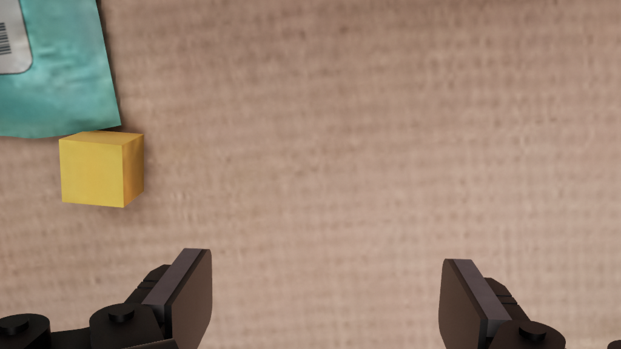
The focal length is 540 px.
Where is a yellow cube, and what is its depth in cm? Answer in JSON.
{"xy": [99, 181], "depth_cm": 29.2}
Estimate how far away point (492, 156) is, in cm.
31.6
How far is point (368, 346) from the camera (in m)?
0.35
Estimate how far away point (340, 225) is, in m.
0.33
